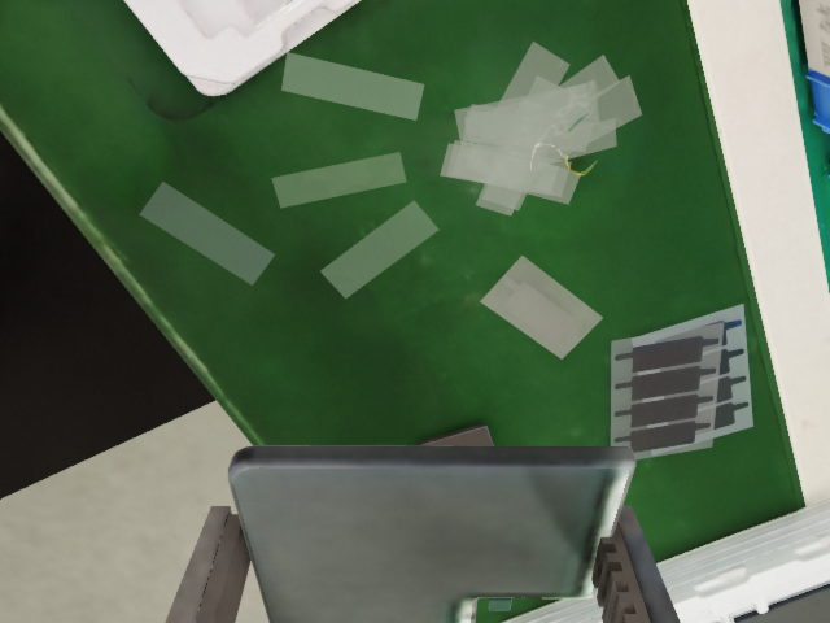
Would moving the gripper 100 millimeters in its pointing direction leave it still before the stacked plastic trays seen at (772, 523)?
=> Yes.
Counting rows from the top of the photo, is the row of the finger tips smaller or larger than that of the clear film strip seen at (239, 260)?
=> Larger.
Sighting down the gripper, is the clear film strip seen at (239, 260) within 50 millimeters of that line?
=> No.
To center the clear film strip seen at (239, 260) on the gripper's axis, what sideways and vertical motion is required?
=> Left 89 millimeters; down 49 millimeters.
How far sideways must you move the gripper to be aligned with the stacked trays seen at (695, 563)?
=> Right 196 millimeters.
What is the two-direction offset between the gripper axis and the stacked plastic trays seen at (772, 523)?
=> Right 250 millimeters; down 270 millimeters.
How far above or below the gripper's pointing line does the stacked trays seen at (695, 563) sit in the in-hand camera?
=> Down 294 millimeters.
